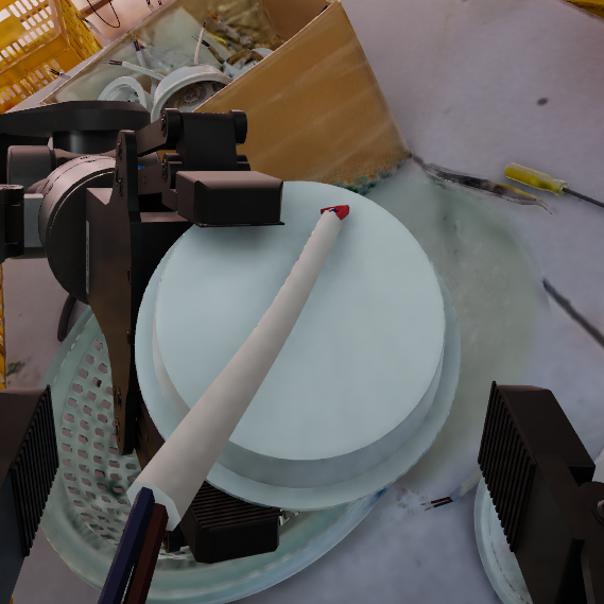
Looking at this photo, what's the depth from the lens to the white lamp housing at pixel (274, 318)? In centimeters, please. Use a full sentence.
From the viewpoint of this photo, the white lamp housing at pixel (274, 318) is 10.6 cm away.
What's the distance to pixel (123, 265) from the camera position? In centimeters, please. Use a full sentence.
Relative to the camera, pixel (123, 265) sits at a depth of 19.1 cm.
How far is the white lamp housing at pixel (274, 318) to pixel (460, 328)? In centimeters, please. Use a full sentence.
The direct distance between the white lamp housing at pixel (274, 318) and pixel (460, 328) works out to 39.1 cm.
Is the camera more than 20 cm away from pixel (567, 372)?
Yes
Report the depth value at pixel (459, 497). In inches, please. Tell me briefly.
The range from the camera to pixel (459, 497) is 16.6 in.
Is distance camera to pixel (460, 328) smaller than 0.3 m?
No
